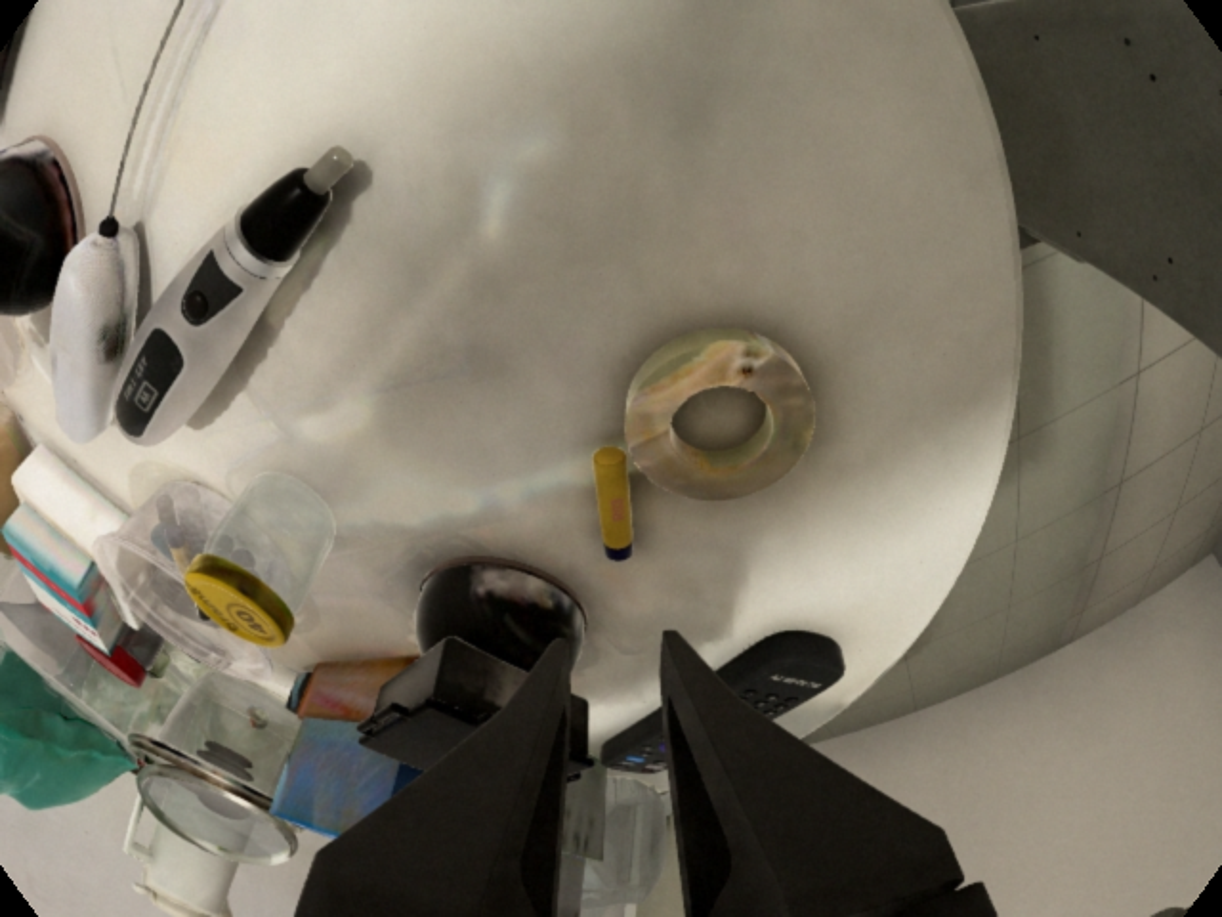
**width of the marbled ring located at [789, 421]?**
~0.049 m

**How far does the camera sit from the white milk frother?**
~0.092 m

**What is the true 3D distance from the marbled ring located at [789, 421] to the white milk frother located at [104, 308]?**
~0.204 m

